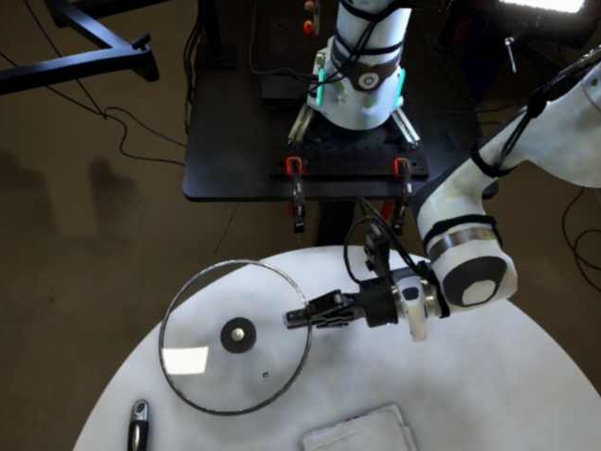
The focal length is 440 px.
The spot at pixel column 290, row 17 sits 106.0 cm from the camera.
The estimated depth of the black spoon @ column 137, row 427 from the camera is 67.3 cm.
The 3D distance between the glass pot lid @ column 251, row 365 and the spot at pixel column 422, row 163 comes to 48.1 cm.
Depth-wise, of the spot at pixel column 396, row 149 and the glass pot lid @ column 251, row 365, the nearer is the glass pot lid @ column 251, row 365.
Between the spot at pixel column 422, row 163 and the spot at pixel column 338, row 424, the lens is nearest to the spot at pixel column 338, row 424.
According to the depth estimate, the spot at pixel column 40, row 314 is 151.0 cm from the camera.
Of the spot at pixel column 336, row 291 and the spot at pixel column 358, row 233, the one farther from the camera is the spot at pixel column 358, row 233.
